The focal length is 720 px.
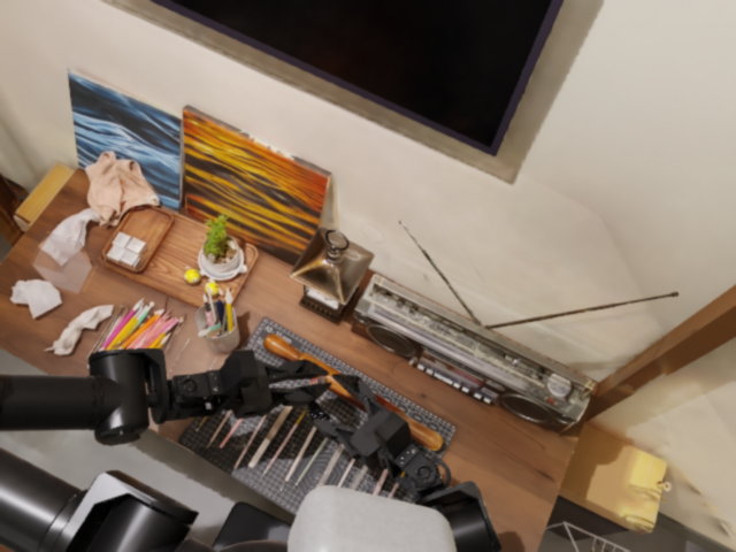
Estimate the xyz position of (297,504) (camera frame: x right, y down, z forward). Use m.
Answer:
(-0.132, 0.426, 1.334)

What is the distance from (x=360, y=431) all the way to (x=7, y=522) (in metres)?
0.554

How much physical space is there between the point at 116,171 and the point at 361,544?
1109 mm

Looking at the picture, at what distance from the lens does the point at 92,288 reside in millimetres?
1477

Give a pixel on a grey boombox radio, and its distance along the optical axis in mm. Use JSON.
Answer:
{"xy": [556, 392], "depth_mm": 1308}

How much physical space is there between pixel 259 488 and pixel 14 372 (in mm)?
1171

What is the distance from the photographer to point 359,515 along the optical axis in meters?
0.654

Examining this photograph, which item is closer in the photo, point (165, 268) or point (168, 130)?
point (168, 130)

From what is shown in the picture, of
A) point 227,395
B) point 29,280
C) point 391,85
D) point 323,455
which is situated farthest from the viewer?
point 29,280

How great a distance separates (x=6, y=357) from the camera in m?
2.152

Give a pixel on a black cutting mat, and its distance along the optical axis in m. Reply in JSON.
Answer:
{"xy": [229, 459], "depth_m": 1.357}

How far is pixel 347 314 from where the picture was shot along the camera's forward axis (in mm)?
1498

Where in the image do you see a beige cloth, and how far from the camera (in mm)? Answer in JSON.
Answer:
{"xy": [119, 192], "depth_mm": 1511}

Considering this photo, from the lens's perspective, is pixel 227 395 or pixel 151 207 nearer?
pixel 227 395

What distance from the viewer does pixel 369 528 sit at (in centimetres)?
64.4

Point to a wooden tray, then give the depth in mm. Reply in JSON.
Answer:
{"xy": [168, 258], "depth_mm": 1511}

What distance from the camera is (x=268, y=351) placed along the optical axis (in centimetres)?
142.7

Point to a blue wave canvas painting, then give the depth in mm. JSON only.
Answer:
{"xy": [110, 125], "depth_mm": 1454}

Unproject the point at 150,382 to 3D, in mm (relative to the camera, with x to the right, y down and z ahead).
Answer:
(-334, 163, 1098)

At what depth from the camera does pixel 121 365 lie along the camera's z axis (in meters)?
1.031

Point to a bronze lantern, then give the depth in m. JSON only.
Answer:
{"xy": [344, 268], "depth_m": 1.328}

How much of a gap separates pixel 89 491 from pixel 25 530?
2.82 inches

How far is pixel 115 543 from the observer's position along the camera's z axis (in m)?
0.748
